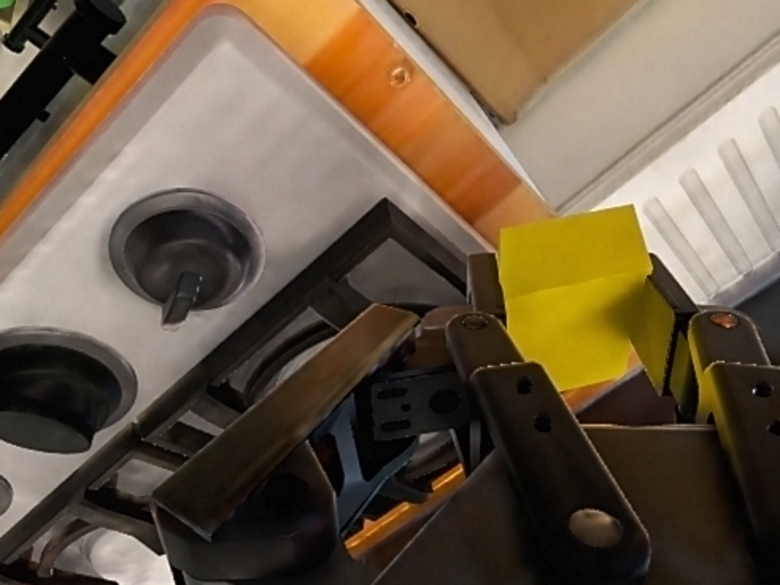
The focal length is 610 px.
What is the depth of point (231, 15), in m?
0.166
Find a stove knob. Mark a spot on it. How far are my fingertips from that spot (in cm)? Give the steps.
Where the fingertips would meet: at (558, 282), depth ≈ 17.0 cm
Stove knob: at (50, 409), depth ≈ 21.0 cm
Ahead = object depth - fingertip depth = 21.0 - 17.0 = 4.0 cm
Right of the fingertips ≈ -16.6 cm
Down from the fingertips ≈ 4.3 cm
Total distance = √(ahead² + right² + down²) = √(4.0² + (-16.6)² + 4.3²) = 17.6 cm
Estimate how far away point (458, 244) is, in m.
0.231
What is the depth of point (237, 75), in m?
0.172
